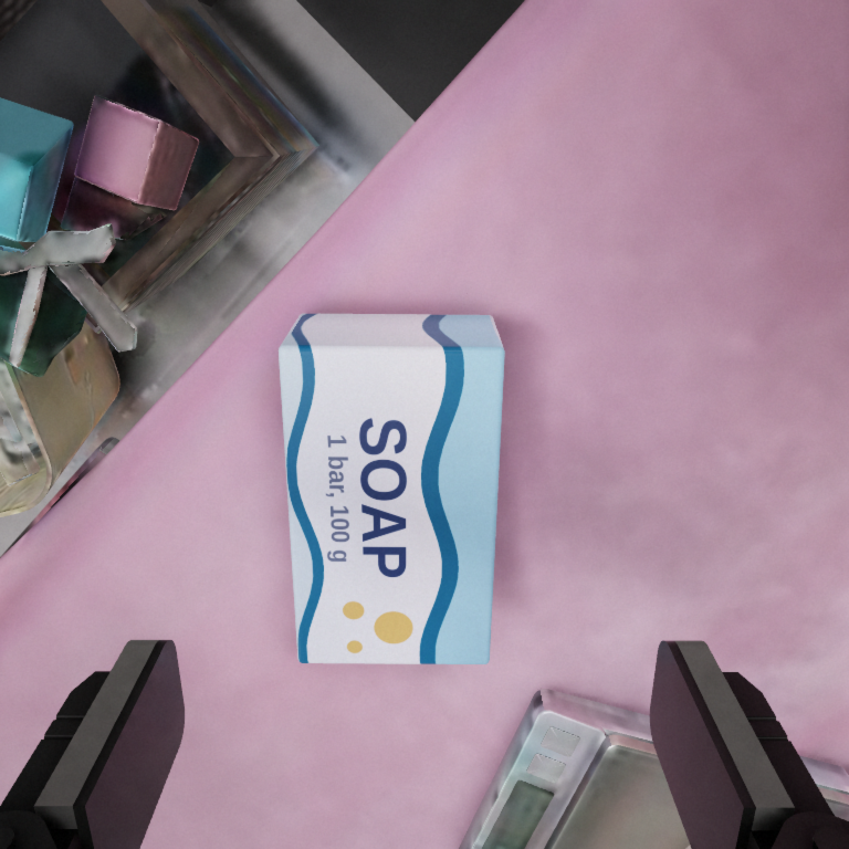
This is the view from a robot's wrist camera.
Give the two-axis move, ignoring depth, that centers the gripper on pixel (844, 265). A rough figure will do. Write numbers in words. Right: twelve centimetres, up: five centimetres
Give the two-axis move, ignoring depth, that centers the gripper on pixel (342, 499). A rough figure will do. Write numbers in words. Left: two centimetres, up: zero centimetres
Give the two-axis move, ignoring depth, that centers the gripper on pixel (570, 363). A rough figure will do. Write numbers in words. Right: four centimetres, up: three centimetres
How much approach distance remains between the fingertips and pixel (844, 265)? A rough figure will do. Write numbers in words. Ten centimetres
